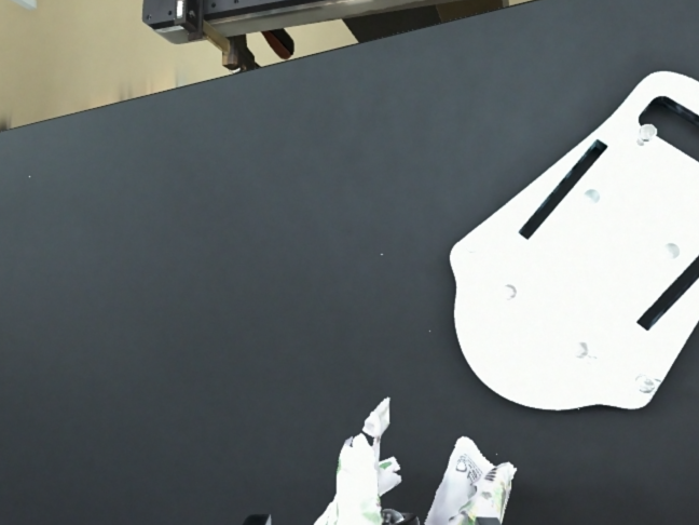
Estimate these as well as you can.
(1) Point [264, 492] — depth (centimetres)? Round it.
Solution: 51
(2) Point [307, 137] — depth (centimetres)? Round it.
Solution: 52
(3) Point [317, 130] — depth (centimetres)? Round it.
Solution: 52
